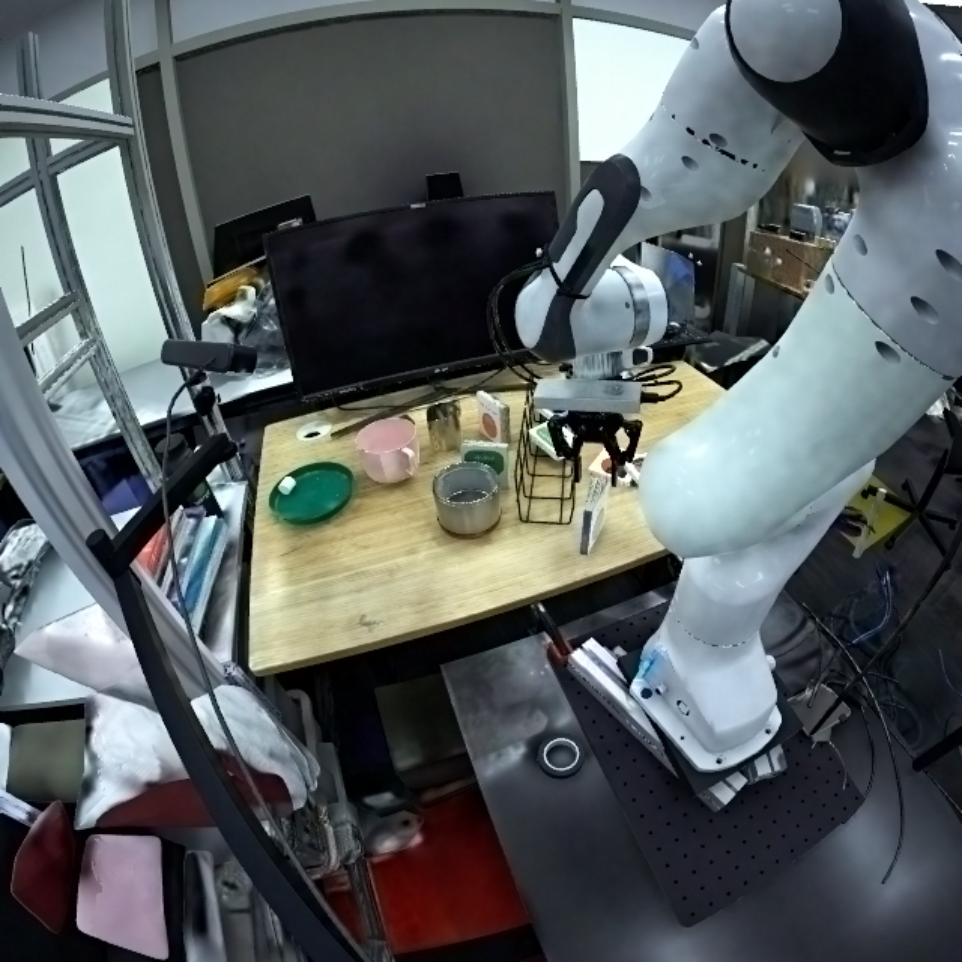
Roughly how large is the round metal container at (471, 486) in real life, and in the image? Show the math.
Real size: about 14.2 cm
Edges: (464, 461), (469, 539)
Size in the image = sqrt((469 - 464)^2 + (539 - 461)^2) = 78 px
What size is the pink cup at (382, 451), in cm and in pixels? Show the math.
Real size: about 12.1 cm
Edges: (359, 458), (418, 443)
Size in the image = sqrt((418 - 359)^2 + (458 - 443)^2) = 61 px
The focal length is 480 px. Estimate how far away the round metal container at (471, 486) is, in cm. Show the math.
Distance = focal length * real size / size in the image = 480 * 14.2 / 78 = 87.4 cm
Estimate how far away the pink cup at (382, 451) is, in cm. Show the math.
Distance = focal length * real size / size in the image = 480 * 12.1 / 61 = 95.2 cm
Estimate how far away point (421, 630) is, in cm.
68.8
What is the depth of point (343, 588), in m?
0.753
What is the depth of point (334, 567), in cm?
79.1
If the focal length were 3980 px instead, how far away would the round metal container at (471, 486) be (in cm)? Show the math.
Distance = focal length * real size / size in the image = 3980 * 14.2 / 78 = 724.6 cm
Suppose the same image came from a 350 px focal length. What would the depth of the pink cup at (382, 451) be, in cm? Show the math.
Distance = focal length * real size / size in the image = 350 * 12.1 / 61 = 69.4 cm
